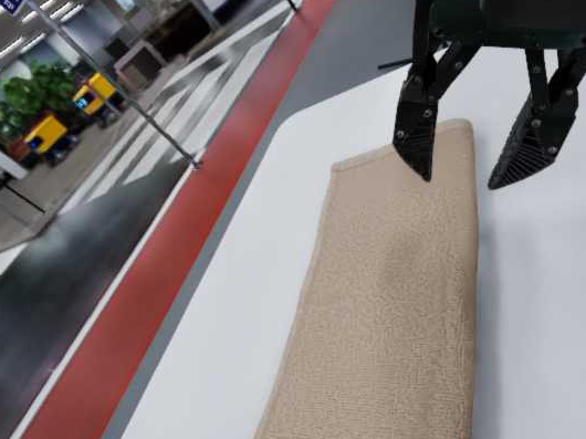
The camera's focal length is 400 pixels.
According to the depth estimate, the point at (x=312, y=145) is 597 mm from the camera.
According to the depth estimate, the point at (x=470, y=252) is 289 mm from the camera.
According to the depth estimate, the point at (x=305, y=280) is 386 mm from the camera.
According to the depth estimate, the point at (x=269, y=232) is 509 mm from the camera.
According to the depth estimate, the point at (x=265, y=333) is 391 mm from the camera.
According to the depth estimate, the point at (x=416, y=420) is 240 mm from the camera.
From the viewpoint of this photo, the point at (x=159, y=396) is 426 mm away.
